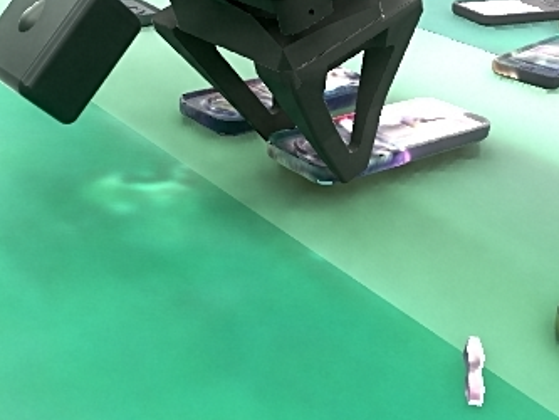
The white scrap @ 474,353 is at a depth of 26 centimeters.
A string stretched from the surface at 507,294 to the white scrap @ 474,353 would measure 5 centimeters.
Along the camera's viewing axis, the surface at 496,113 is 46 centimeters out.
